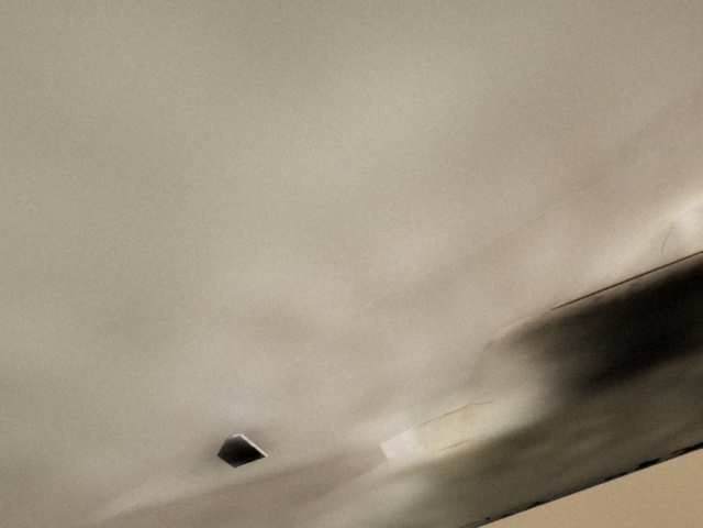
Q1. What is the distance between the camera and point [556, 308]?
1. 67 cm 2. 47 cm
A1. 1

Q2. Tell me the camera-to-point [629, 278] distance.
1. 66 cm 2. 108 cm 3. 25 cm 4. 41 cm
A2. 1

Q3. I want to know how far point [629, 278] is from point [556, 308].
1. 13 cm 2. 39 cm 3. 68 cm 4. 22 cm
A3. 1

